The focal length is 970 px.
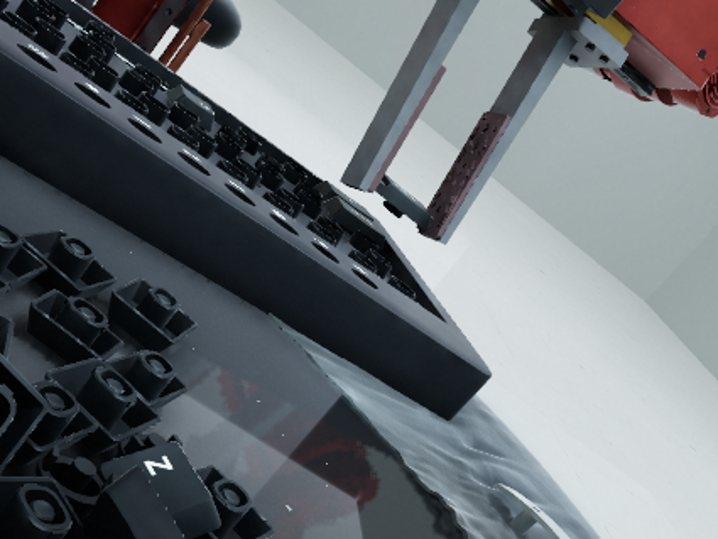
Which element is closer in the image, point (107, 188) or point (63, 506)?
point (63, 506)

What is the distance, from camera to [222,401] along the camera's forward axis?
22.2 centimetres

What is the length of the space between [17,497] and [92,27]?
26.4cm

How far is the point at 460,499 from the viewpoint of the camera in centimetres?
27.0

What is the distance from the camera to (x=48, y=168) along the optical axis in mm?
254

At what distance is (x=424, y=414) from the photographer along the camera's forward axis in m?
0.310

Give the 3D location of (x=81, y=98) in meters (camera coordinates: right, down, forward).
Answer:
(-0.071, -0.043, 0.252)

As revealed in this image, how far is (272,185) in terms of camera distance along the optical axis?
363 mm

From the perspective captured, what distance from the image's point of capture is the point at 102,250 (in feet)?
0.806

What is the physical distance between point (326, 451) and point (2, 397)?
111mm

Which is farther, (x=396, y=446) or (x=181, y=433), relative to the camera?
(x=396, y=446)

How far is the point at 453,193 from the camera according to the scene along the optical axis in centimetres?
37.9

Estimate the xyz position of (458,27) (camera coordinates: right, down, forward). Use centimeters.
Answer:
(3.7, -8.8, 35.9)

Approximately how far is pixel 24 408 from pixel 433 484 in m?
0.141

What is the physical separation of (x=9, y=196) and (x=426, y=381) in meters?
0.141

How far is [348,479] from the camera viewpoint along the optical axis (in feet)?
0.767

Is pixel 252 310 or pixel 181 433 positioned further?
pixel 252 310
